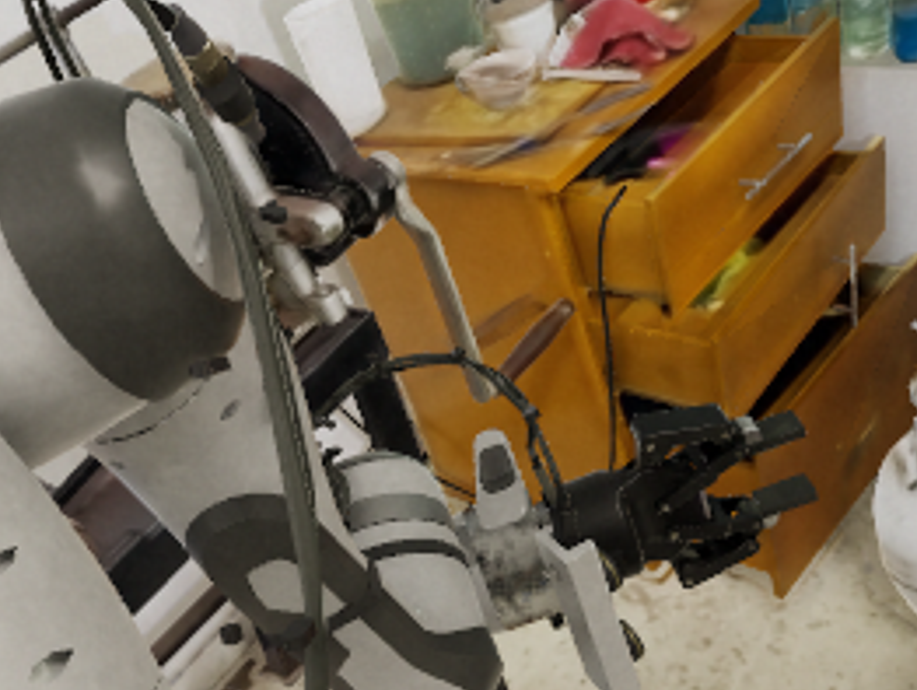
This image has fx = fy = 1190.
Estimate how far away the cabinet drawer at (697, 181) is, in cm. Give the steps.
Actual size: about 48.5 cm
Edges: (579, 286), (839, 56)
Apparent size = sqrt((839 - 579)^2 + (286 - 56)^2) = 347 px
Depth = focal length * actual size / apparent size = 1190 * 48.5 / 347 = 166.3 cm
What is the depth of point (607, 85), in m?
1.641
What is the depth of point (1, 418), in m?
0.358
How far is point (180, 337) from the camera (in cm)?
35.2
